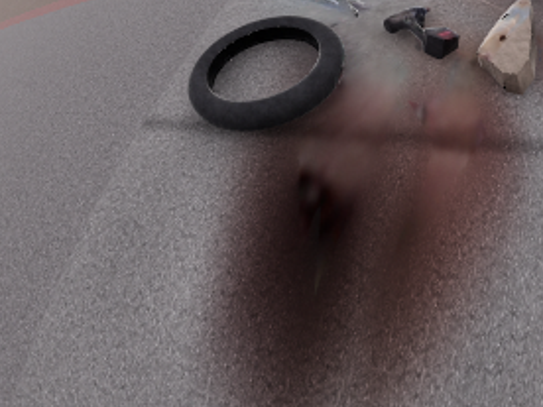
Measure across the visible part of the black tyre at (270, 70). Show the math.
Actual span ≈ 50.7 cm
Endpoints: (194, 109), (339, 37)
Span in the image = √((339 − 194)² + (109 − 37)²) = 162 px
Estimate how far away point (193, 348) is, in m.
0.751
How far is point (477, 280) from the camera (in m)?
0.726
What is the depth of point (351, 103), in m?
1.114
